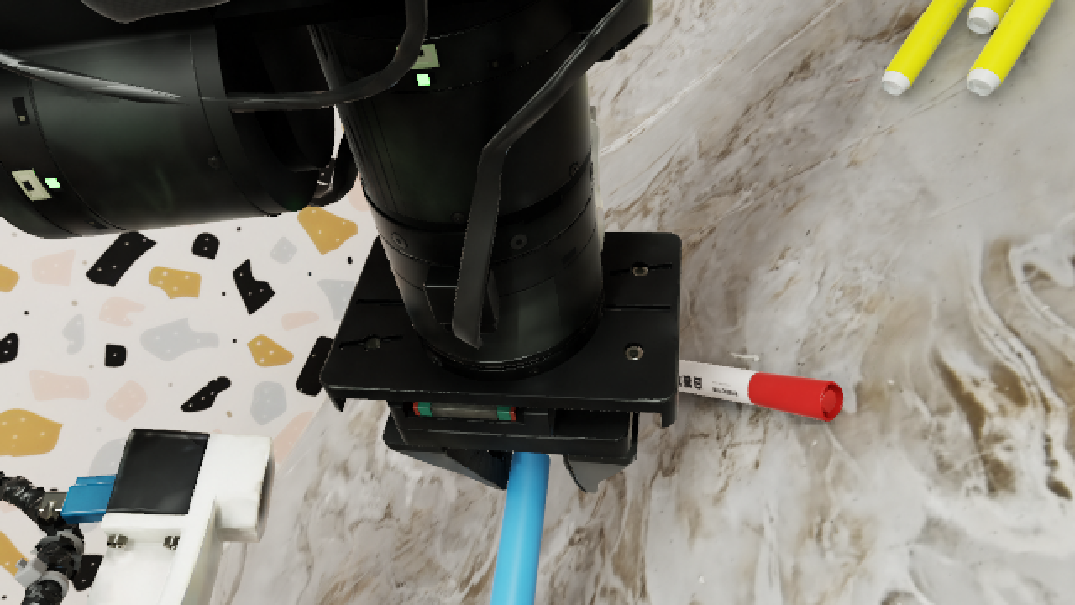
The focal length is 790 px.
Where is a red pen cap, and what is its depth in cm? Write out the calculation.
Location: (785, 397)
Opposite edges: (749, 385), (843, 404)
Apparent size = √((843 - 749)² + (404 - 385)²) = 96 px
True size ≈ 4.0 cm
Depth = focal length × true size / apparent size = 790 × 4.0 / 96 = 32.9 cm
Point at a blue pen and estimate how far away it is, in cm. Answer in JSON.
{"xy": [523, 484], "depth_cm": 28.8}
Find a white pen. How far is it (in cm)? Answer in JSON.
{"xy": [718, 375], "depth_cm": 37.2}
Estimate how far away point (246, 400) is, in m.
0.704
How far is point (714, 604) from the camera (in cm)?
32.8
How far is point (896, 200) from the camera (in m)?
0.377
